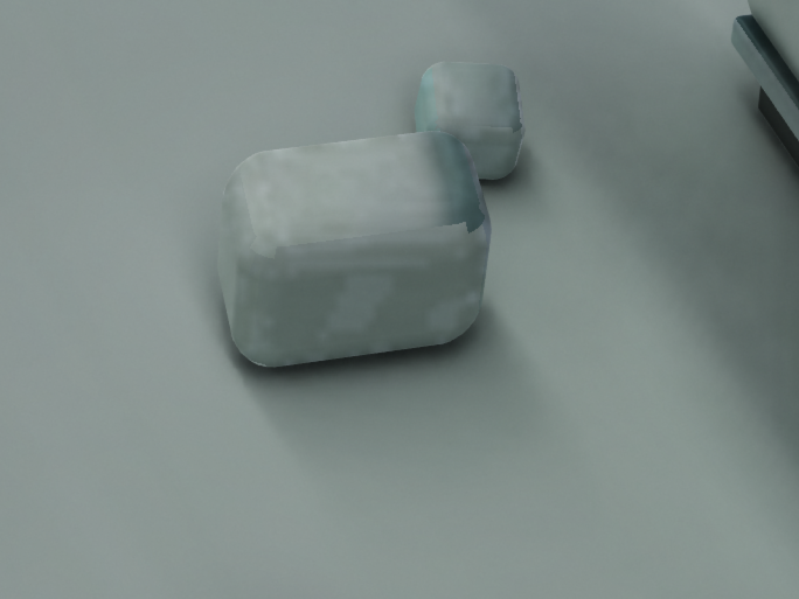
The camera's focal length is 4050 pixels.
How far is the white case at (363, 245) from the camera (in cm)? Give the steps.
Actual span ≈ 7.6 cm
Edges: (217, 266), (491, 228)
Apparent span = √((491 − 217)² + (266 − 228)²) = 277 px
Depth = focal length × actual span / apparent span = 4050 × 7.6 / 277 = 111.1 cm
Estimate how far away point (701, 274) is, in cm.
117.8
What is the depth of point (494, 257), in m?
1.17
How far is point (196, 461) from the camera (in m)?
1.09
